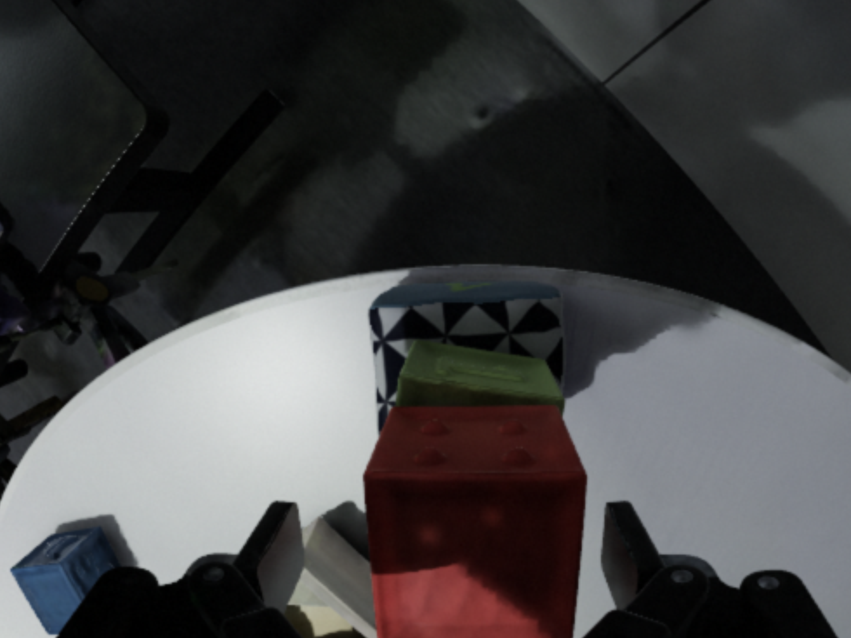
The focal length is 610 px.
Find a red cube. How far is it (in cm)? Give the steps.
Pixel: (483, 564)
Endpoints: (366, 528), (583, 525)
Size in pixels = sqrt((583 - 366)^2 + (528 - 525)^2) = 217 px
Physical size: about 5.3 cm
Distance = focal length * physical size / size in pixels = 610 * 5.3 / 217 = 14.9 cm
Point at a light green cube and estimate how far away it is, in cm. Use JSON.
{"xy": [421, 381], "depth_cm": 19.1}
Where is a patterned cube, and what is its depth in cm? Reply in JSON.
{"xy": [461, 319], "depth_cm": 24.1}
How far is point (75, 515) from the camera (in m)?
0.346
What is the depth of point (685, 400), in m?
0.331
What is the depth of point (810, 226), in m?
0.982
